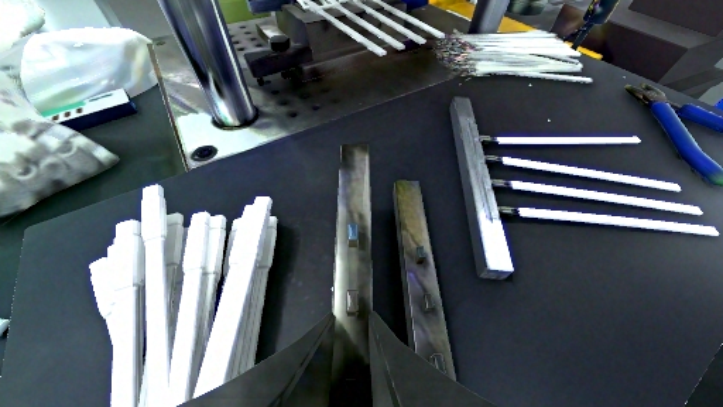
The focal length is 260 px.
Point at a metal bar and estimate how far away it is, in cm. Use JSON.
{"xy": [356, 362], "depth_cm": 9.2}
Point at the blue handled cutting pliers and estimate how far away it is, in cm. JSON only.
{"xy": [657, 105], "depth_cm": 27.6}
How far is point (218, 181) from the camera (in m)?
0.21
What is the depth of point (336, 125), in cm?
26.4
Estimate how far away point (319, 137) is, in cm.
25.1
